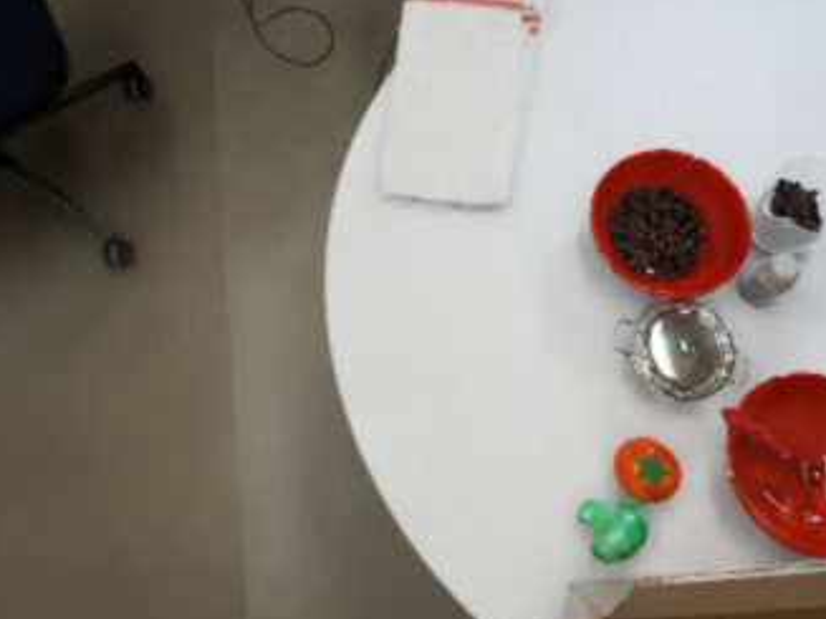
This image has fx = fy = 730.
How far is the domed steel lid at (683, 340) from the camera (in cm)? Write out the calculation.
True size ≈ 10.1 cm
Edge pixels: (683, 298), (683, 401)
Size in pixels = 401 − 298 = 103 px
Distance = focal length × true size / size in pixels = 730 × 10.1 / 103 = 71.6 cm
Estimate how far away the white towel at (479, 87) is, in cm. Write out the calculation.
True size ≈ 15.8 cm
Edge pixels: (394, 73), (527, 95)
Size in pixels = √((527 − 394)² + (95 − 73)²) = 135 px
Distance = focal length × true size / size in pixels = 730 × 15.8 / 135 = 85.4 cm
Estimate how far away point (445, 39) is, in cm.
86.1
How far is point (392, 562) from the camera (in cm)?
135.9
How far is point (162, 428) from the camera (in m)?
1.452
